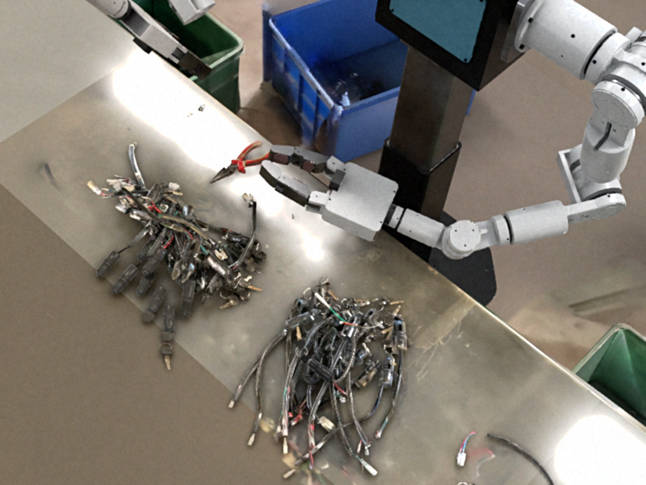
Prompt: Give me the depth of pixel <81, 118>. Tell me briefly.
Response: 2.50 m, roughly.

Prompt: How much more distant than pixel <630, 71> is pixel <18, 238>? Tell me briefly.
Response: Close to 0.36 m.

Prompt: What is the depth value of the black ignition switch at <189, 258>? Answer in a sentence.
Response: It's 2.18 m away.

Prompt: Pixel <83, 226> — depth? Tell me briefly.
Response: Looks like 2.33 m.

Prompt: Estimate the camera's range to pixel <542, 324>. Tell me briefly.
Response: Roughly 3.22 m.

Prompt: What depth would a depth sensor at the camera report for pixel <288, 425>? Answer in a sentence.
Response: The depth is 2.08 m.

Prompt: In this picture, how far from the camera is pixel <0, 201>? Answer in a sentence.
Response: I'd say 2.34 m.

